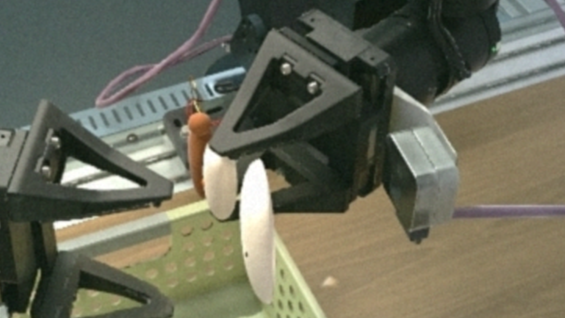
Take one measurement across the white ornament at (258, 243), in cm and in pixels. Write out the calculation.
Actual span: about 7.0 cm
Opposite edges: (253, 163), (262, 300)
Apparent span = sqrt((262 - 253)^2 + (300 - 163)^2) = 137 px
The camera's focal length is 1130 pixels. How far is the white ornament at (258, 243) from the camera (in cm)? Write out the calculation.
Distance = focal length * actual span / apparent span = 1130 * 7.0 / 137 = 57.7 cm
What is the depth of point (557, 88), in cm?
99.1
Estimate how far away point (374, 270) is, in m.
0.86
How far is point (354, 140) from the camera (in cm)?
62.5
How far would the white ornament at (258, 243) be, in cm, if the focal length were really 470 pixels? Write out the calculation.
Distance = focal length * actual span / apparent span = 470 * 7.0 / 137 = 24.0 cm
